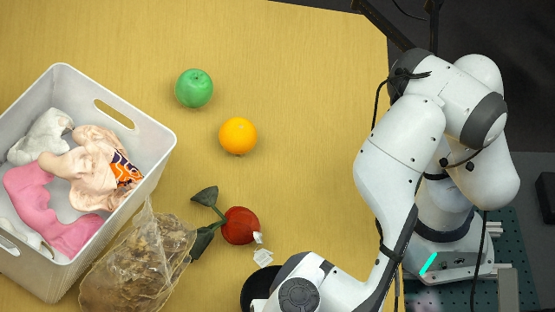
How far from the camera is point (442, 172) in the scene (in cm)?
309.0

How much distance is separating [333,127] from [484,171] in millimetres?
492

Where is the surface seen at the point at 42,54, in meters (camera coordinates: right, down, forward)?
(-0.482, -0.208, 3.339)

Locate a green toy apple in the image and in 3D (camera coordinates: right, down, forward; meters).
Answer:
(192,90), at (-0.171, -0.132, 3.296)

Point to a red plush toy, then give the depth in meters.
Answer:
[243,220], 3.131 meters

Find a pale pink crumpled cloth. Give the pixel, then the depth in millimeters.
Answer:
[107, 160], 3113 millimeters

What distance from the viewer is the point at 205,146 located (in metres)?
3.302

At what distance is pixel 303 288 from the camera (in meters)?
2.658

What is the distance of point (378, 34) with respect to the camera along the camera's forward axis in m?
3.596

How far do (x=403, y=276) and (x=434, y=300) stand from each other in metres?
0.079

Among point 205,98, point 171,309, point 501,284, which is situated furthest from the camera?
point 205,98

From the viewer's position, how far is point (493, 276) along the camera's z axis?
3.399 m

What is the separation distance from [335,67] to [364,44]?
103 millimetres

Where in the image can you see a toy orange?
(230, 136)

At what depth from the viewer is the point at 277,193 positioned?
327.7 centimetres

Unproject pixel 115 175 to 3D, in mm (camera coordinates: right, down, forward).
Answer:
(-306, 37, 3089)

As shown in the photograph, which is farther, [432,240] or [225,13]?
[225,13]

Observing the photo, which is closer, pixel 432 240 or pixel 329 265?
pixel 329 265

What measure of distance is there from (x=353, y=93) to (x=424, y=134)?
809 mm

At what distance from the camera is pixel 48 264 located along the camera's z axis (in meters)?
2.891

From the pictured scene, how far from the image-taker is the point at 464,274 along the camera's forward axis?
333.3cm
